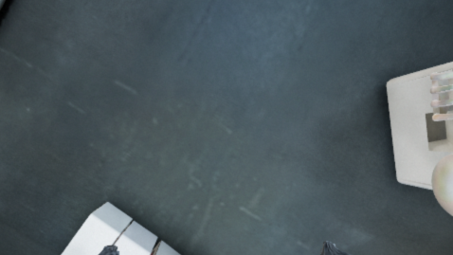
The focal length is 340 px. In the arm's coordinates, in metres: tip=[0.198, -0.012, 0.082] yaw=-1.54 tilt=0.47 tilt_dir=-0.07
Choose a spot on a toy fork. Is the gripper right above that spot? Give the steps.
Toy fork: pixel (440, 88)
Spot straight below the gripper: (212, 193)
Offset right in the picture ≈ 0.097 m
Offset up in the picture ≈ 0.060 m
Picture right, in the arm's axes = (cos(yaw), sin(yaw)) = (cos(-1.54), sin(-1.54)) = (0.031, -1.000)
Picture up, in the arm's axes = (-sin(yaw), cos(yaw)) = (1.000, 0.031)
Move = offset right × picture right + offset up × picture up = 0.097 × (0.031, -1.000) + 0.060 × (1.000, 0.031) = (0.063, -0.095) m
New position = tip + move = (0.198, -0.012) + (0.063, -0.095) = (0.261, -0.107) m
Length of the move = √(0.063² + (-0.095)²) = 0.114 m
Lined up (within 0.02 m)? 0.114 ≥ 0.02, so no
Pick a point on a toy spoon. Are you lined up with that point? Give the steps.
Toy spoon: pixel (450, 166)
Spot straight below the gripper: (212, 193)
Offset right in the picture ≈ 0.102 m
Offset up in the picture ≈ 0.026 m
Picture right, in the arm's axes = (cos(yaw), sin(yaw)) = (cos(-1.54), sin(-1.54)) = (0.031, -1.000)
Picture up, in the arm's axes = (-sin(yaw), cos(yaw)) = (1.000, 0.031)
Move = offset right × picture right + offset up × picture up = 0.102 × (0.031, -1.000) + 0.026 × (1.000, 0.031) = (0.029, -0.101) m
New position = tip + move = (0.198, -0.012) + (0.029, -0.101) = (0.227, -0.113) m
Length of the move = √(0.029² + (-0.101)²) = 0.105 m
Lined up (within 0.02 m)? 0.105 ≥ 0.02, so no
